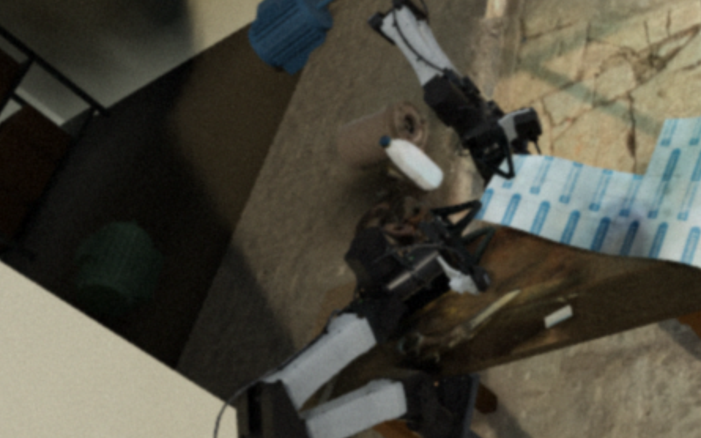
Question: Between the large metal scissors at column 467, row 330 and the white plastic bottle at column 432, row 178, which is nearer the lens?
Answer: The large metal scissors is closest.

Question: Between the point at column 317, row 202 and the point at column 632, row 210, which is nearer the lens?
Answer: The point at column 632, row 210 is closest.

Question: Between the point at column 114, row 345 and the point at column 389, row 397, which is nearer the lens?
Answer: The point at column 389, row 397 is closest.

Question: Q: distance between the large metal scissors at column 467, row 330 and the white plastic bottle at column 432, row 178, in m?
Answer: ~1.03 m

Question: What is the depth value of the point at column 577, row 256, in m?
Answer: I'd say 1.56 m.

